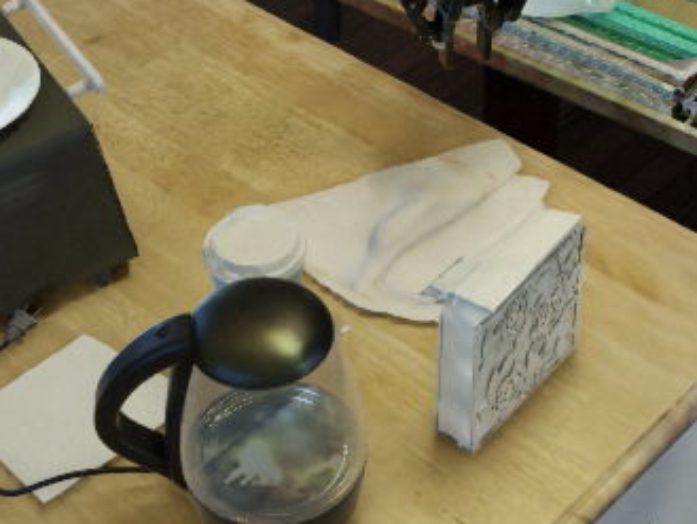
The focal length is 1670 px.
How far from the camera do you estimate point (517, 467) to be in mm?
1459

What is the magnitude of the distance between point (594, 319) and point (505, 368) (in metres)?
0.171

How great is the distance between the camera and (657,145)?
314.0cm

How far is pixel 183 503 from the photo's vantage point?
1.443m

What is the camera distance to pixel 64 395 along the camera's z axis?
1527 mm

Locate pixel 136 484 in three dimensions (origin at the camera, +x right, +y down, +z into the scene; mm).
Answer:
(-184, 193, 1459)

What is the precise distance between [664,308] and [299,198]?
37.8 cm

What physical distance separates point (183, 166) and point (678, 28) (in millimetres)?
586

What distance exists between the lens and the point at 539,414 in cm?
150.0

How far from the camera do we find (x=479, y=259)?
1394 mm

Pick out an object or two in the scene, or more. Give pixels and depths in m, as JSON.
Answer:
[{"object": "power cord", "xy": [18, 327], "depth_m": 1.582}, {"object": "glass electric kettle", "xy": [276, 361], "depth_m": 1.267}, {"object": "napkin holder", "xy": [507, 249], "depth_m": 1.402}]

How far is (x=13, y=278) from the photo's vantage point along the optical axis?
155.8cm

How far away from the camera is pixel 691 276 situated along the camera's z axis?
1.614 meters

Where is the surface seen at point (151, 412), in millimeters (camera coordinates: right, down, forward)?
(-177, 135, 1508)
